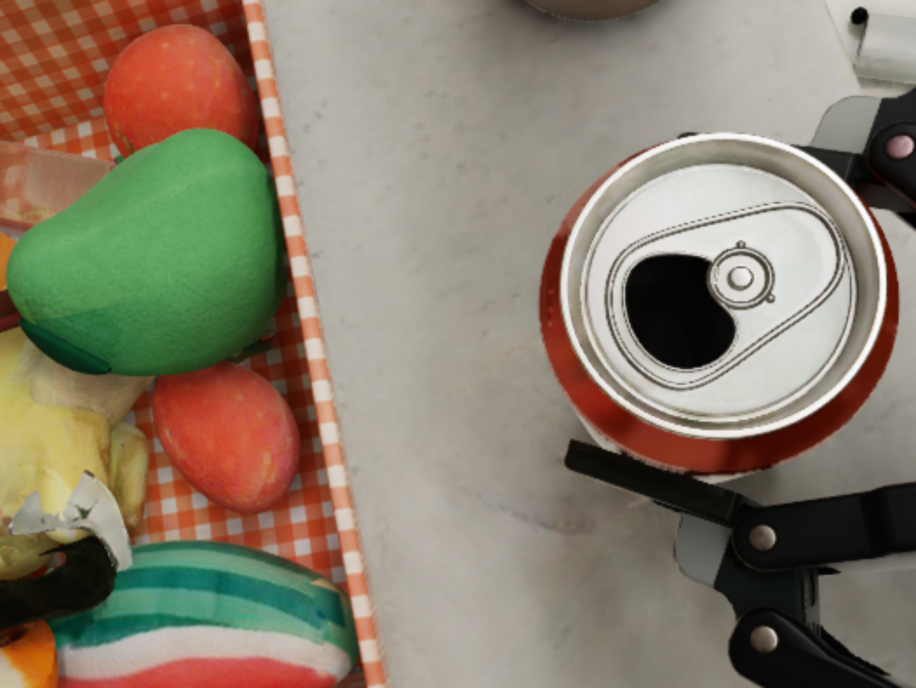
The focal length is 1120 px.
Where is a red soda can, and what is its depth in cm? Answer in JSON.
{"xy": [659, 333], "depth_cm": 29.5}
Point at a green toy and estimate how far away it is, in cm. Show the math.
Pixel: (147, 286)
Endpoints: (73, 203), (194, 370)
Apparent size = √((194 - 73)² + (370 - 203)²) = 206 px
Actual size ≈ 5.9 cm
Distance from the camera = focal length × actual size / apparent size = 1120 × 5.9 / 206 = 32.1 cm
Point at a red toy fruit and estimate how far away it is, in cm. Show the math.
Pixel: (253, 445)
Endpoints: (161, 444), (292, 413)
Apparent size = √((292 - 161)² + (444 - 413)²) = 135 px
Actual size ≈ 4.2 cm
Distance from the camera = focal length × actual size / apparent size = 1120 × 4.2 / 135 = 34.8 cm
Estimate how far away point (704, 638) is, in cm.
33.8
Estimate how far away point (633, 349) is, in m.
0.202
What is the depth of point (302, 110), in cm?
39.1
